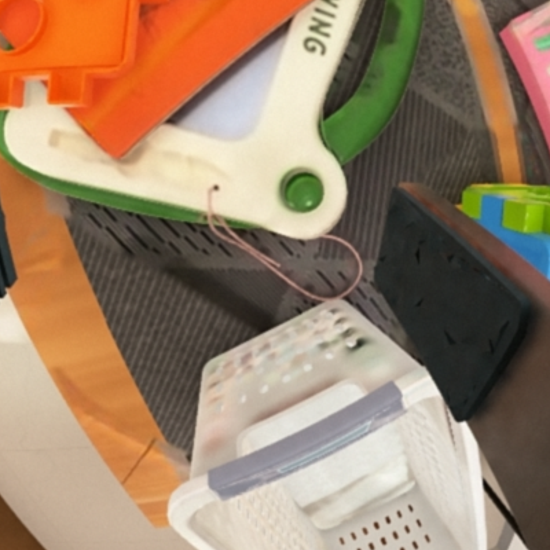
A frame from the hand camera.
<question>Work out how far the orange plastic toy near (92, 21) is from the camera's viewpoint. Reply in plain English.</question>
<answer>About 13.7 centimeters from the camera.</answer>
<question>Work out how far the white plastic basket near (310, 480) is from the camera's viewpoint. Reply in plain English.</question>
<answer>About 30.2 centimeters from the camera.</answer>
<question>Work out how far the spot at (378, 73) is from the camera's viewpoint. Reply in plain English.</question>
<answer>About 19.0 centimeters from the camera.</answer>
